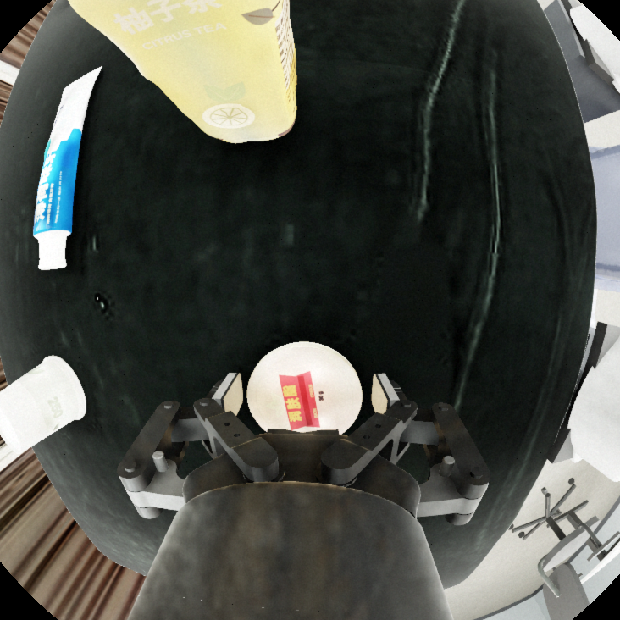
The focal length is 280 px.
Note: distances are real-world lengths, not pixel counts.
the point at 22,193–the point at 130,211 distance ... 181 mm
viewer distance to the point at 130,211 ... 171 mm
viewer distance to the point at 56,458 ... 232 mm
